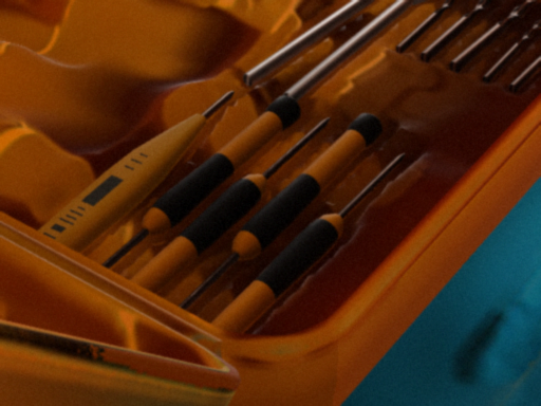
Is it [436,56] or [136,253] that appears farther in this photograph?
[436,56]

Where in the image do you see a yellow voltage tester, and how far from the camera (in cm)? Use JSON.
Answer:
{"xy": [71, 228], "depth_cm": 44.5}

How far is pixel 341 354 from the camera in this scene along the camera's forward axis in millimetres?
377

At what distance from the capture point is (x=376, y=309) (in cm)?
38.4

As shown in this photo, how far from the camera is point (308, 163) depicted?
0.480 meters

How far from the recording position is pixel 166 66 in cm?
52.6

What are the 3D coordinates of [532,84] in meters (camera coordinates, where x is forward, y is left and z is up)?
(0.505, -0.098, 0.045)

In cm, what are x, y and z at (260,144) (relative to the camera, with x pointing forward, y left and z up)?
(48.3, 0.4, 2.1)

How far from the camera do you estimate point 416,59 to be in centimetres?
52.2

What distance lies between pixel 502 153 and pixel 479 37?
0.118 m

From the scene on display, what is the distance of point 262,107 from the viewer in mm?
502

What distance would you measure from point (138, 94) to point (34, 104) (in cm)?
3.9

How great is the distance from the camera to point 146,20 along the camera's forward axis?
541mm

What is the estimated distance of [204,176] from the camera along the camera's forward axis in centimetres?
46.4

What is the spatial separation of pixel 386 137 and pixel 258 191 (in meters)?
0.059

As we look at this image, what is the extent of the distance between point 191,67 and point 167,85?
0.054ft

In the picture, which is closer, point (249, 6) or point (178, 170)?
point (178, 170)

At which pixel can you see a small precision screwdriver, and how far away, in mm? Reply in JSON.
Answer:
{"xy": [253, 232], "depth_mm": 442}

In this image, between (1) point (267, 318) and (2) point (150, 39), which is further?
(2) point (150, 39)
